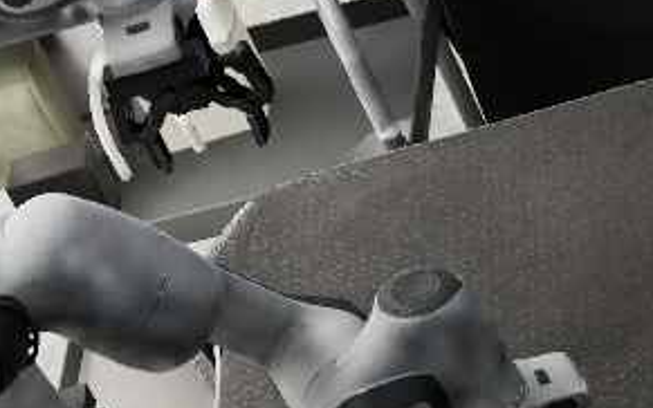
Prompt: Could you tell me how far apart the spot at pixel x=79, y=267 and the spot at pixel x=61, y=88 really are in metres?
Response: 1.73 m

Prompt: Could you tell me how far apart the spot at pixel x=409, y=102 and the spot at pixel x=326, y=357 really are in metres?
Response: 1.44 m

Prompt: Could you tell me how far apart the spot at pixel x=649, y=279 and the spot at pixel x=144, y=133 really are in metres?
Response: 0.52 m

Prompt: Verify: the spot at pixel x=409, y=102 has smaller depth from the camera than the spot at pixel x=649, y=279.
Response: no

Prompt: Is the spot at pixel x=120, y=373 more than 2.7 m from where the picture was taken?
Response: yes

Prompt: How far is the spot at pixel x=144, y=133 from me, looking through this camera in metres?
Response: 3.24 m

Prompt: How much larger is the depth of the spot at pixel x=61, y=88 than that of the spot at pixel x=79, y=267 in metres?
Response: 1.71 m

